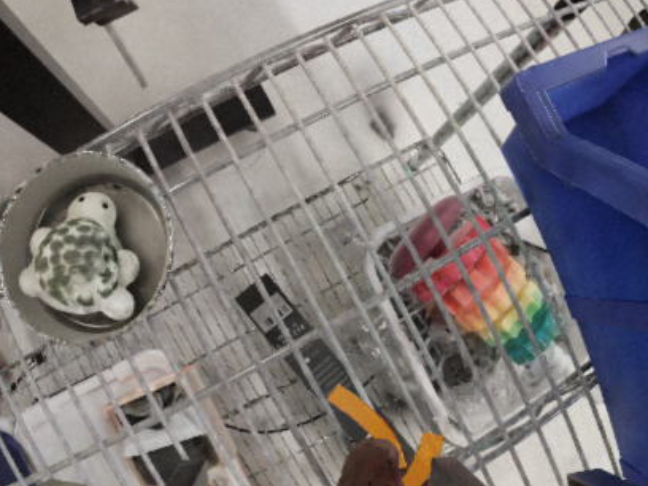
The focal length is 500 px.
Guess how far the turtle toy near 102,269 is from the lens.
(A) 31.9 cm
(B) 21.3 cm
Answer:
B
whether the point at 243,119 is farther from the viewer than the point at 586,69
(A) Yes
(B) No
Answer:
A
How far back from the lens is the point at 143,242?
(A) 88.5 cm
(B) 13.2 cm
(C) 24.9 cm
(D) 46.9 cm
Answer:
C
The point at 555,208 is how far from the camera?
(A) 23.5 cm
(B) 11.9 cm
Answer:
A
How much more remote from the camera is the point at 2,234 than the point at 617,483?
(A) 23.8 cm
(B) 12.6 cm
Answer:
B
